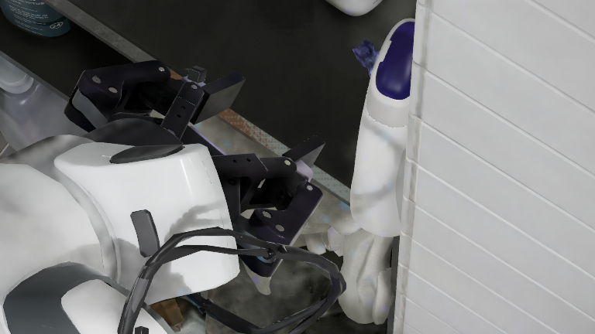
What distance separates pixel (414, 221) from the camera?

4.0 feet.

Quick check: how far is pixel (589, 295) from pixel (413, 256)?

0.6 feet.

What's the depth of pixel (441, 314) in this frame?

4.5 feet.

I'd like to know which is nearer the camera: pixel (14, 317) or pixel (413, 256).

Pixel (14, 317).

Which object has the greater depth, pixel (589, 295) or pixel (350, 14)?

Pixel (350, 14).

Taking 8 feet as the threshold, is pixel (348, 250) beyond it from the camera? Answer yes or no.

No.

